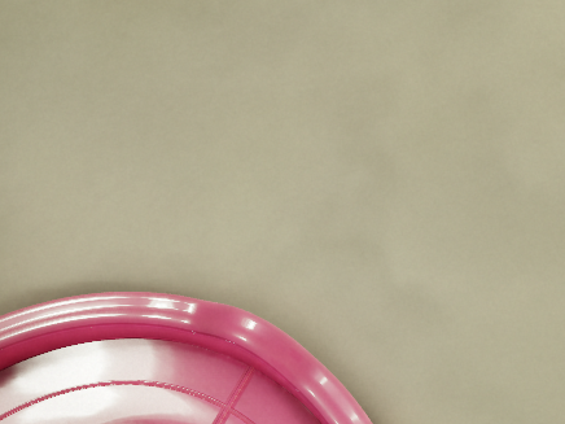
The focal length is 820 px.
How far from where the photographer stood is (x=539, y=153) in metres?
0.278

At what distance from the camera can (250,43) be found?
31.7cm

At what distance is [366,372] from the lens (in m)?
0.248

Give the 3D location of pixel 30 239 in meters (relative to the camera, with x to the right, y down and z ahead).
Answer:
(-0.083, 0.008, 0.286)

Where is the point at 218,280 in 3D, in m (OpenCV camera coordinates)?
(-0.020, 0.022, 0.269)

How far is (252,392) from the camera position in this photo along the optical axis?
248mm

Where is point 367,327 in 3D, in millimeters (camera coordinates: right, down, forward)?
(27, 35, 255)

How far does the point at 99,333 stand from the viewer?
0.257m

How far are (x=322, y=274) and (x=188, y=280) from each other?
0.141 ft

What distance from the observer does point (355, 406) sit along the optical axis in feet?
0.744

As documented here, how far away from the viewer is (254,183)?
286mm

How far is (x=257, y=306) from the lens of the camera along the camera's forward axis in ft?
0.863

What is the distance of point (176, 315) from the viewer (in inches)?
9.74
